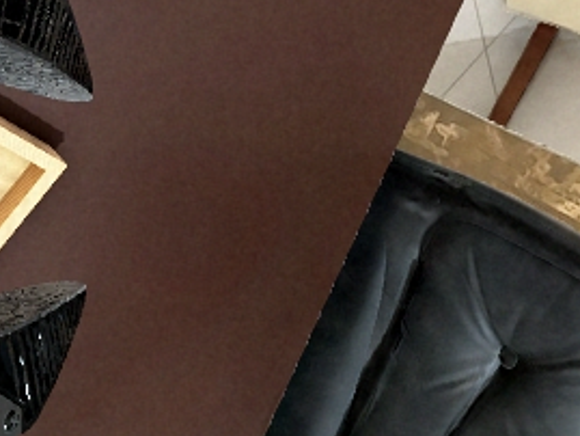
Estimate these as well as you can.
Point (x=445, y=249) appears at a camera distance of 0.602 m.
In this photo, of point (x=70, y=393) and point (x=46, y=121), the one closer to the camera is point (x=46, y=121).
Along the camera's viewing axis, point (x=233, y=247) is 0.507 m out.
Between point (x=7, y=139) and point (x=89, y=283), the greater distance from the camera belongs to point (x=89, y=283).
